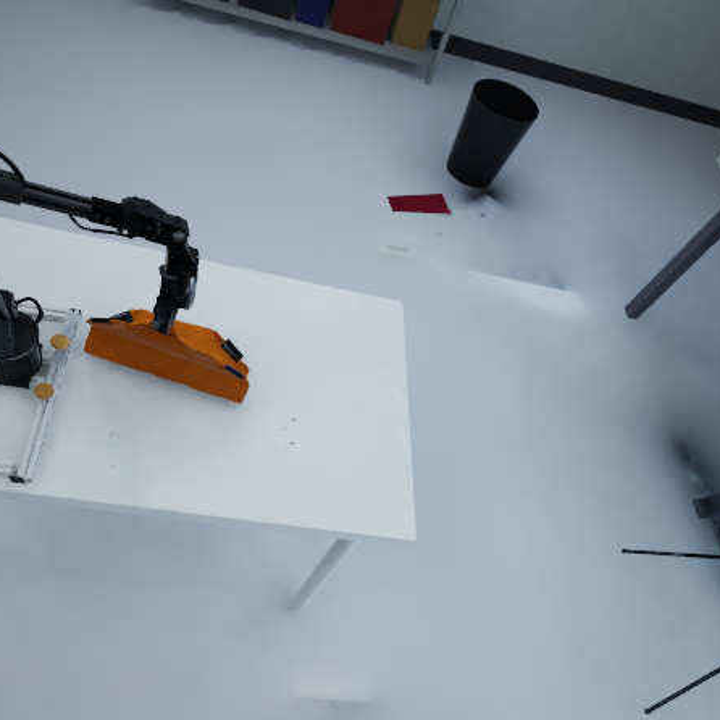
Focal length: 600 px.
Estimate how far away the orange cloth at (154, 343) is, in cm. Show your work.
Actual size ≈ 29.7 cm
Opposite edges: (87, 321), (248, 374)
Size in pixels = √((248 - 87)² + (374 - 321)²) = 169 px
Distance from the camera = focal length × actual size / size in pixels = 600 × 29.7 / 169 = 105.4 cm
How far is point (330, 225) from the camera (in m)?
2.538
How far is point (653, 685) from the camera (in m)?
1.797
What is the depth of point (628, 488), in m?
2.177
